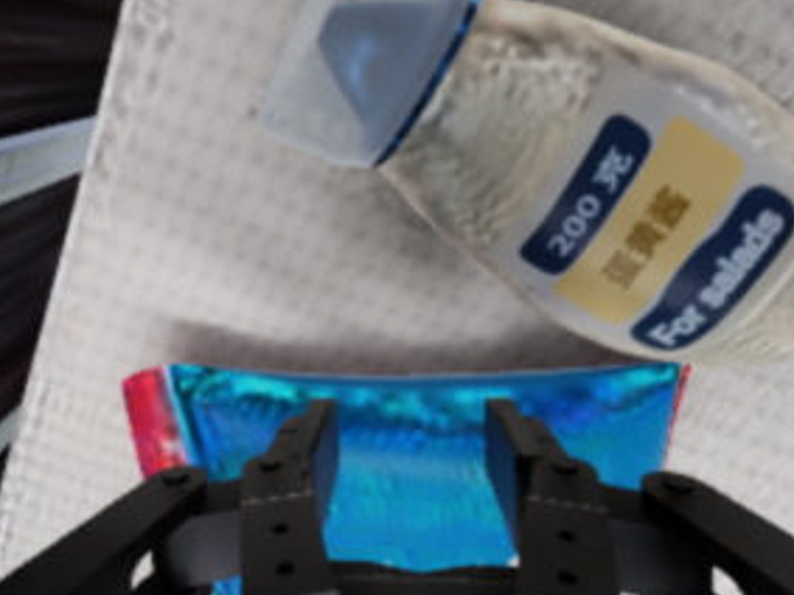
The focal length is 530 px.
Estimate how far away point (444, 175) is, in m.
0.119
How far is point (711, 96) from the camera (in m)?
0.113
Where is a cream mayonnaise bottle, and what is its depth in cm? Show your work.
Position in the image: (627, 183)
Endpoints: (561, 325), (711, 61)
Apparent size = √((711 - 561)² + (325 - 61)²) = 304 px
Real size ≈ 6.8 cm
Depth = focal length · real size / apparent size = 530 · 6.8 / 304 = 11.9 cm
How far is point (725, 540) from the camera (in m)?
0.082
